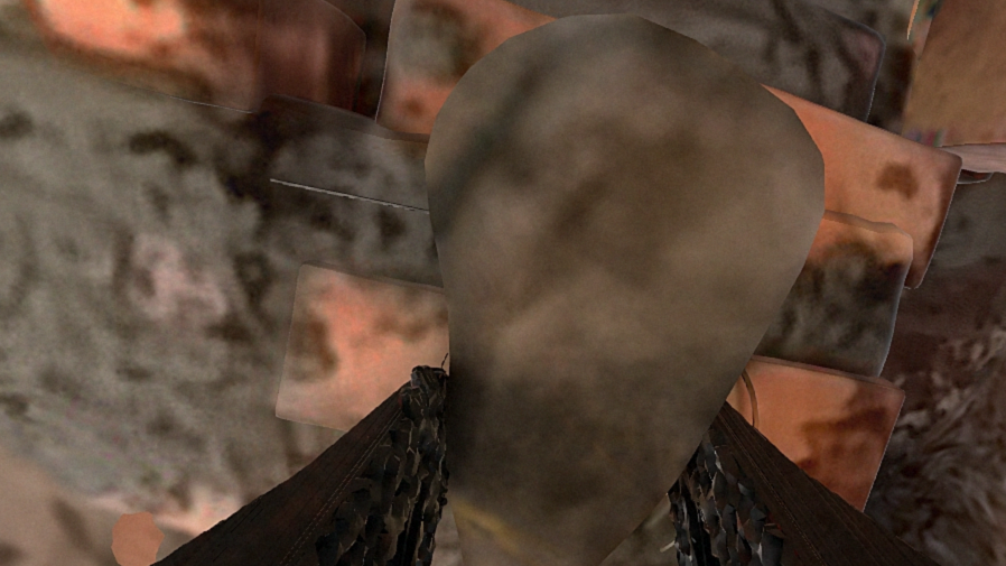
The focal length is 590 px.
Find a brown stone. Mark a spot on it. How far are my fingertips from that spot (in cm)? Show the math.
Where the fingertips would meet: at (558, 396), depth ≈ 10.3 cm
Brown stone: at (566, 169), depth ≈ 7.9 cm
Forward = object depth − fingertip depth = 7.9 − 10.3 = -2.4 cm
Right of the fingertips ≈ 0.2 cm
Down from the fingertips ≈ -3.6 cm
Total distance = √(forward² + right² + down²) = √((-2.4)² + 0.2² + (-3.6)²) = 4.3 cm
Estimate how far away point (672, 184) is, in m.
0.076
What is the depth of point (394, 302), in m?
0.141
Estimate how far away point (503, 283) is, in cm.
8.4
